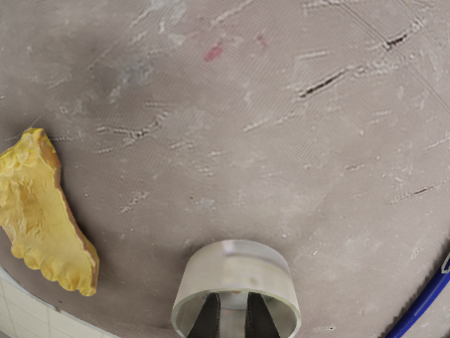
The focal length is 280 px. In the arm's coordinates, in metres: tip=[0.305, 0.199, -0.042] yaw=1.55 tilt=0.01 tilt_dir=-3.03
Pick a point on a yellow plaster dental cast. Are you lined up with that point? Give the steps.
Yellow plaster dental cast: pixel (21, 193)
Spot straight below the gripper: (234, 286)
Offset right in the image ≈ -0.082 m
Offset up in the image ≈ 0.034 m
Image right, in the arm's axes = (cos(yaw), sin(yaw)) = (cos(1.55), sin(1.55)) = (0.021, 1.000)
Image up, in the arm's axes = (-sin(yaw), cos(yaw)) = (-1.000, 0.021)
Move = offset right * image right + offset up * image up = -0.082 * (0.021, 1.000) + 0.034 * (-1.000, 0.021) = (-0.036, -0.081) m
Target = tip + move = (0.305, 0.199) + (-0.036, -0.081) = (0.269, 0.118) m
Distance to move = sqrt((-0.036)^2 + (-0.081)^2) = 0.089 m
Lined up (within 0.02 m)? 0.089 >= 0.02, so no
